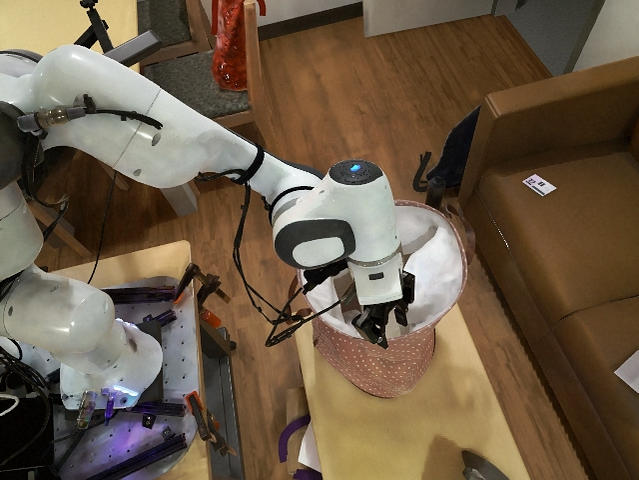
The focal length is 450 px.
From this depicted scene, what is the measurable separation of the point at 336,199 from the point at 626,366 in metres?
1.063

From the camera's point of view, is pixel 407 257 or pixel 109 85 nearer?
pixel 109 85

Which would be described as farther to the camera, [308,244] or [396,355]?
[396,355]

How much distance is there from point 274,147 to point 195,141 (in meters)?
1.605

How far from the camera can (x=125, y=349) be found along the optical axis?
86.8cm

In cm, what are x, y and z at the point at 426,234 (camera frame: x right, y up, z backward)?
(26.0, 1.3, -108.7)

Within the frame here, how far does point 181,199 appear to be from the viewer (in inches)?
82.32

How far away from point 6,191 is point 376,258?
489 millimetres

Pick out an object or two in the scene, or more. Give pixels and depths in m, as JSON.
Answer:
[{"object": "small white rectangle", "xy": [538, 185], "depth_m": 1.516}]

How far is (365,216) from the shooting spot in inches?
23.32

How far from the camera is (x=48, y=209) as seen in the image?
2.034 m

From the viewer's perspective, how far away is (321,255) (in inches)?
23.97

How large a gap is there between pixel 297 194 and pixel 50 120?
0.312 metres

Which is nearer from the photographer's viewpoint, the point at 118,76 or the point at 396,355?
the point at 118,76

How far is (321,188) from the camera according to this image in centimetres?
59.6

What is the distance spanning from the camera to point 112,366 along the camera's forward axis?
0.855m

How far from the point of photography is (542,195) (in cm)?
149.1

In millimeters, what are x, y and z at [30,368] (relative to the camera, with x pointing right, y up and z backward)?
(-653, -290, -1011)
